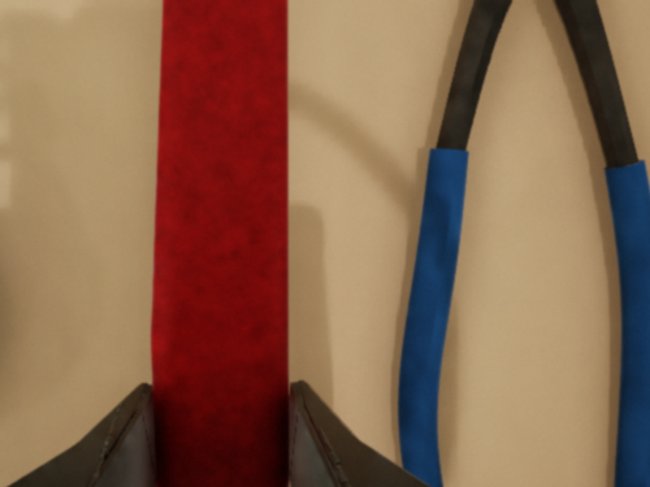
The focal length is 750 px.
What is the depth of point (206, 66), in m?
0.127
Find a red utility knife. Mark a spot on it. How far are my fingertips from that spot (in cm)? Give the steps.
Where the fingertips would meet: at (221, 375), depth ≈ 14.1 cm
Red utility knife: at (204, 135), depth ≈ 12.9 cm
Ahead = object depth - fingertip depth = 12.9 - 14.1 = -1.2 cm
Right of the fingertips ≈ -0.2 cm
Down from the fingertips ≈ -4.3 cm
Distance = √(ahead² + right² + down²) = √((-1.2)² + (-0.2)² + (-4.3)²) = 4.5 cm
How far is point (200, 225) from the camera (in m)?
0.131
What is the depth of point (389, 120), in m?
0.175
